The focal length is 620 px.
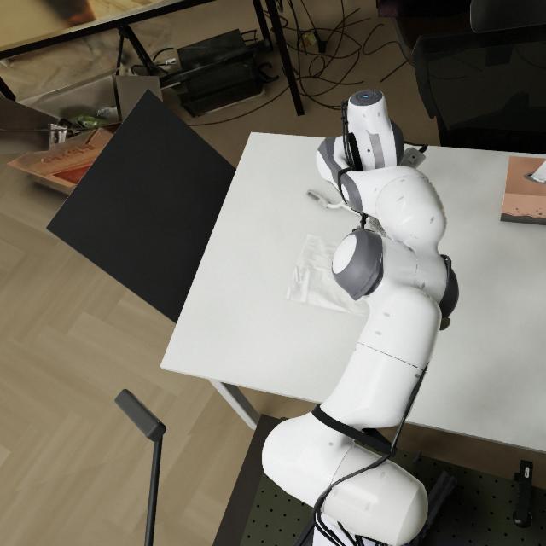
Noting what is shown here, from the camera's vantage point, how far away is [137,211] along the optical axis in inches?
70.01

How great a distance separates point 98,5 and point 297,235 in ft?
4.347

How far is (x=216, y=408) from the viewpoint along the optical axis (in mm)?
2276

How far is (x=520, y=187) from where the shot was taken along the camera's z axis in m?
1.498

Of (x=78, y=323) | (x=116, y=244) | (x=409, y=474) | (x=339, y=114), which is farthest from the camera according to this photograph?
(x=339, y=114)

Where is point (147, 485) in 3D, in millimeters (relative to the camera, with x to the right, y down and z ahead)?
(-444, 750, 2188)

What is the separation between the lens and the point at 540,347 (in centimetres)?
141.8

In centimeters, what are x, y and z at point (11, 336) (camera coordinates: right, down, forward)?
(-111.6, 27.1, 264.9)

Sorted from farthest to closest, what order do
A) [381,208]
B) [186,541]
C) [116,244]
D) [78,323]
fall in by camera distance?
[78,323] → [186,541] → [116,244] → [381,208]

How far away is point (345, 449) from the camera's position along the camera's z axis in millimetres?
895

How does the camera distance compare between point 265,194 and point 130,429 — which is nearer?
point 265,194

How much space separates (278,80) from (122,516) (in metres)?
2.093

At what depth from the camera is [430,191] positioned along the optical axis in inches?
40.20

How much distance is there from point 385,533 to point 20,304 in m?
2.277

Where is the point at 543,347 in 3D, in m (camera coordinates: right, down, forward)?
(0.616, 0.170, 1.417)

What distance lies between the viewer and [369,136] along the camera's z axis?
126.8 centimetres

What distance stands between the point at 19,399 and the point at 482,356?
185.5 centimetres

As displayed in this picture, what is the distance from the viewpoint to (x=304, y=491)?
2.918 feet

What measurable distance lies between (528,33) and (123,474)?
1.900 meters

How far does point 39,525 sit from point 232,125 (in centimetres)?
189.3

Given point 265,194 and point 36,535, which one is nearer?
point 265,194

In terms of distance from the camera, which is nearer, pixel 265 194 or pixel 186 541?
pixel 265 194

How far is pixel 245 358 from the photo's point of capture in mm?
1565
